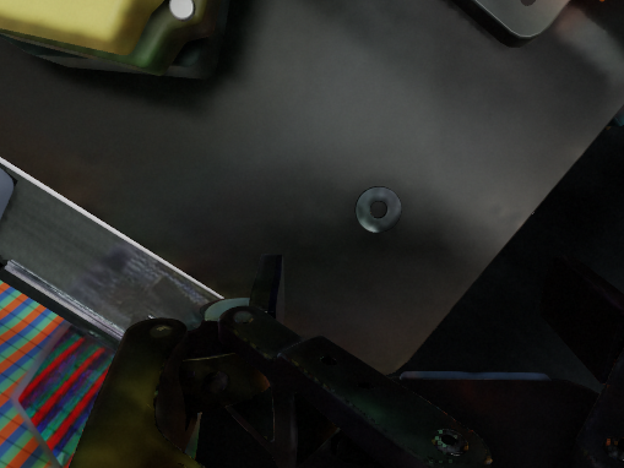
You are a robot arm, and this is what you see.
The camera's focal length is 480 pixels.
Operator: how much further back is the spot at x=31, y=370 compared to the washer at x=392, y=218
1) 10.4 inches 2) 22.5 inches
Robot: 2
Operator: Tell me how far into the scene the spot at x=130, y=91 sits, measured from the camera.
1) 4.0 inches 2) 14.1 inches 3) 7.5 inches 4) 26.4 inches
Robot: 3
Operator: Find the distance between the spot at x=204, y=166 and the camera.
1) 13.5 inches 2) 4.4 inches 3) 23.6 inches 4) 7.7 inches
Robot: 4
Operator: How much more remote from the camera is the spot at x=183, y=316 than the spot at x=379, y=245?
1) 53.0 inches 2) 34.9 inches 3) 15.2 inches 4) 23.0 inches
Robot: 2
Operator: How far is the spot at x=204, y=166 located from the washer at x=392, y=218?
1) 3.1 inches 2) 5.0 inches
Robot: 1
Operator: Could you estimate how far the spot at x=340, y=425 is from the camera?
1) 3.2 inches 2) 23.2 inches 3) 12.0 inches 4) 6.2 inches
Robot: 1
